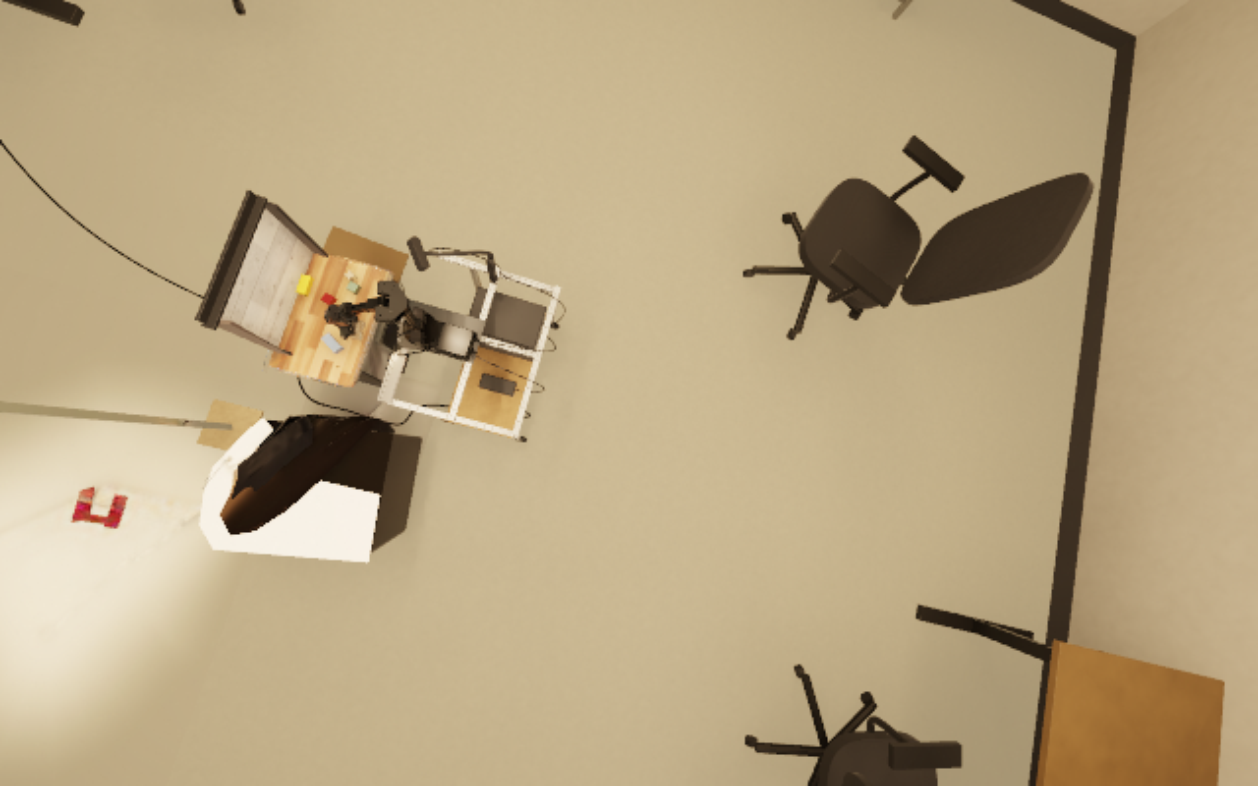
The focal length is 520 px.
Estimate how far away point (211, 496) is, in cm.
157.8
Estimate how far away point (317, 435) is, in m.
1.63
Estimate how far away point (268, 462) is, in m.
1.59
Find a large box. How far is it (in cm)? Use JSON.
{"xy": [366, 476], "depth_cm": 167.1}
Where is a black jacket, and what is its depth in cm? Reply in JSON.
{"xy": [291, 478], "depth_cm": 160.0}
